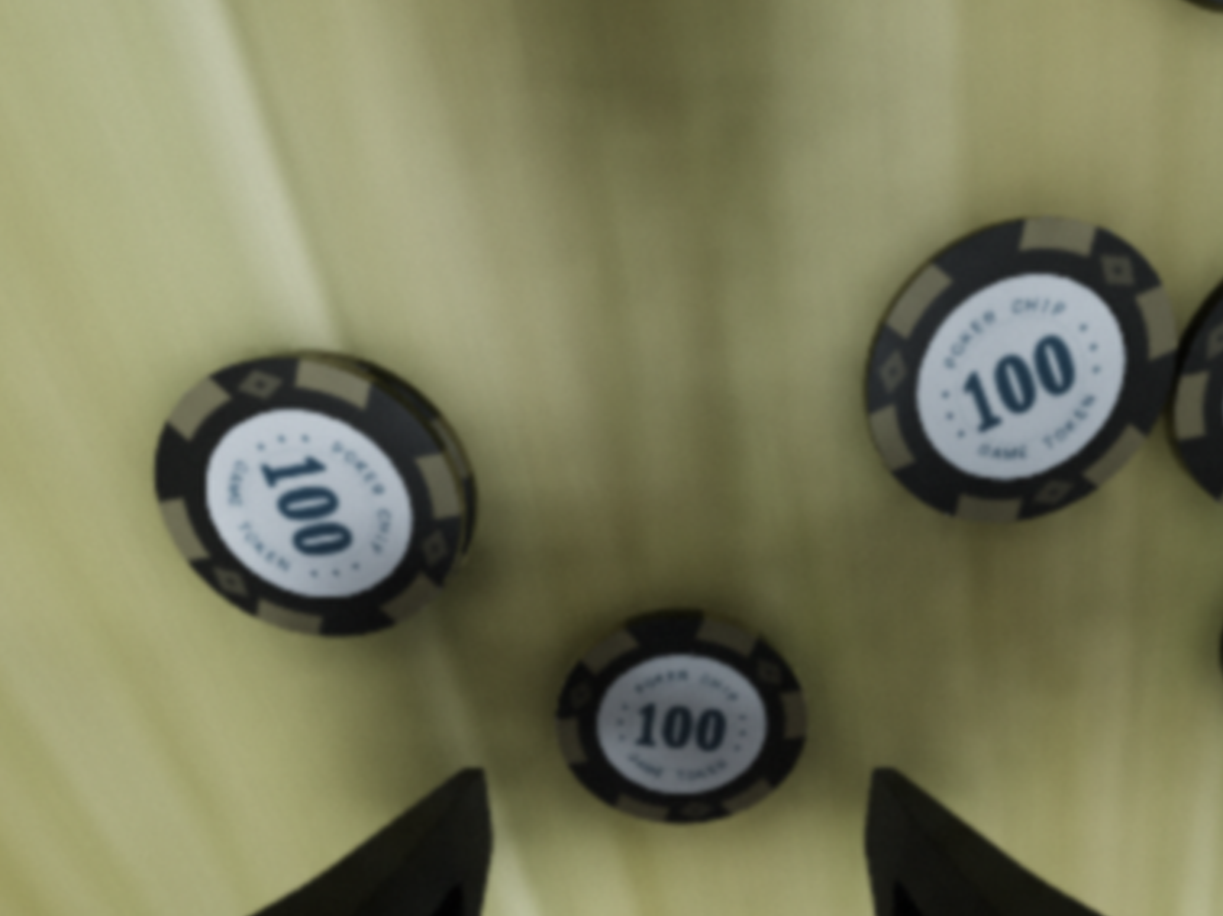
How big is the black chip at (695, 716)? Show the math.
Physical span ≈ 4.0 cm
Edges: (555, 716), (805, 716)
Span in pixels = 805 − 555 = 250 px
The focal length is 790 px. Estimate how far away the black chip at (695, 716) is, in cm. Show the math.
Depth = focal length × physical span / span in pixels = 790 × 4.0 / 250 = 12.6 cm
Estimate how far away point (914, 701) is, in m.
0.129
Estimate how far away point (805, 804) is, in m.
0.137
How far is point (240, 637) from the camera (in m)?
0.122
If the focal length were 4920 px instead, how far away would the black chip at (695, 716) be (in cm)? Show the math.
Depth = focal length × physical span / span in pixels = 4920 × 4.0 / 250 = 78.7 cm
